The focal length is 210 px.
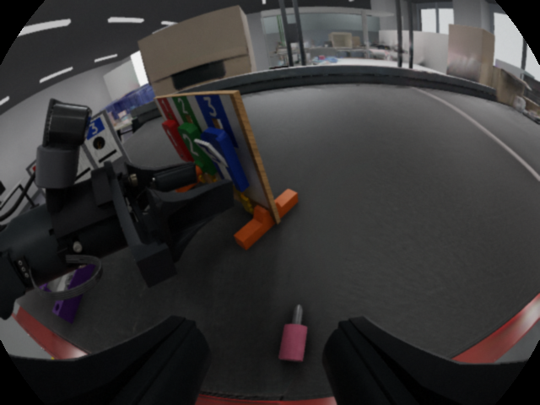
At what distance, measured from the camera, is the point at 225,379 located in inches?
5.13

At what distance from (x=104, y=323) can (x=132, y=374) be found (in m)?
0.25

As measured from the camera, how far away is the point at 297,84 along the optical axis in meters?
0.78

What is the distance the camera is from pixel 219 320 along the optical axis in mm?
173

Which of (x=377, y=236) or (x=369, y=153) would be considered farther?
(x=369, y=153)

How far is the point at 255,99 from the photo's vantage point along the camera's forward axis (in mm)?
716

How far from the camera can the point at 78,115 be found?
0.243 ft

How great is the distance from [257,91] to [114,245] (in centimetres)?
84.6

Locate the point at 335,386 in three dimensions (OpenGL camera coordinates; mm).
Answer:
(18, -51, -40)

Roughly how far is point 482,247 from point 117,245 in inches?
15.05

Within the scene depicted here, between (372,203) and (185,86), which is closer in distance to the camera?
(372,203)

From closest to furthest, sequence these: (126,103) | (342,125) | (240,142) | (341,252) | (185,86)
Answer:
1. (240,142)
2. (341,252)
3. (342,125)
4. (185,86)
5. (126,103)

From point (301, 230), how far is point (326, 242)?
3.3 cm

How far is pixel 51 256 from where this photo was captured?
0.08m

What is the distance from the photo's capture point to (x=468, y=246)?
0.555ft

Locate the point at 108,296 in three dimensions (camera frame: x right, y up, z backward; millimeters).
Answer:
(-214, -124, -198)

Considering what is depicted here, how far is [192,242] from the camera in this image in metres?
0.25
